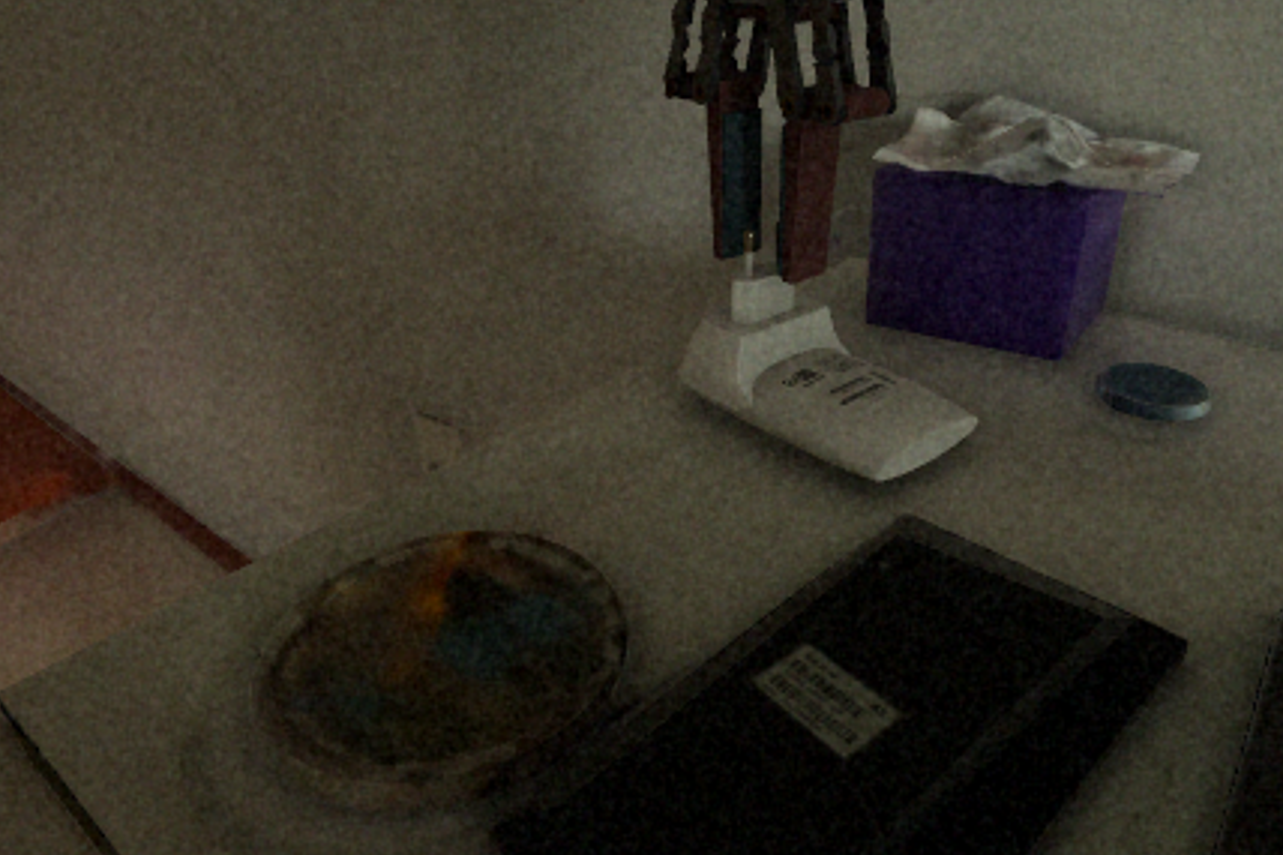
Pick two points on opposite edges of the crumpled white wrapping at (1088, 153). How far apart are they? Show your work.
True size ~ 12.5 cm
Edges: (911, 124), (1192, 171)
Size in the image = sqrt((1192 - 911)**2 + (171 - 124)**2) = 285 px
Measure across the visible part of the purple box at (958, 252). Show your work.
True size ~ 12.1 cm
Edges: (869, 236), (1108, 280)
Size in the image = sqrt((1108 - 869)**2 + (280 - 236)**2) = 243 px
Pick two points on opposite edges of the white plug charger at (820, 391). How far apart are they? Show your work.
True size ~ 9.7 cm
Edges: (731, 304), (903, 473)
Size in the image = sqrt((903 - 731)**2 + (473 - 304)**2) = 241 px
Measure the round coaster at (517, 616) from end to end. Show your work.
True size ~ 9.8 cm
Edges: (256, 731), (622, 609)
Size in the image = sqrt((622 - 256)**2 + (731 - 609)**2) = 386 px
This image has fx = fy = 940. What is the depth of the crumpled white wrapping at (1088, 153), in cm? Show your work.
Distance = focal length * true size / size in the image = 940 * 12.5 / 285 = 41.2 cm
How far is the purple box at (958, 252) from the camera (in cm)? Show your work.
Distance = focal length * true size / size in the image = 940 * 12.1 / 243 = 46.8 cm
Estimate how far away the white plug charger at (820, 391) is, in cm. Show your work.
Distance = focal length * true size / size in the image = 940 * 9.7 / 241 = 37.8 cm
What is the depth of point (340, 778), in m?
0.22
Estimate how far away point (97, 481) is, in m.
1.73
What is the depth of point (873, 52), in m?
0.33
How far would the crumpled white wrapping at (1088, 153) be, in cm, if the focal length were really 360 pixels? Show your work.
Distance = focal length * true size / size in the image = 360 * 12.5 / 285 = 15.8 cm
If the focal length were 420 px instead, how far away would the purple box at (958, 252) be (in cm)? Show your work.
Distance = focal length * true size / size in the image = 420 * 12.1 / 243 = 20.9 cm
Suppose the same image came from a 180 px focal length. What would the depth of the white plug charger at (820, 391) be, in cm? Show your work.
Distance = focal length * true size / size in the image = 180 * 9.7 / 241 = 7.2 cm
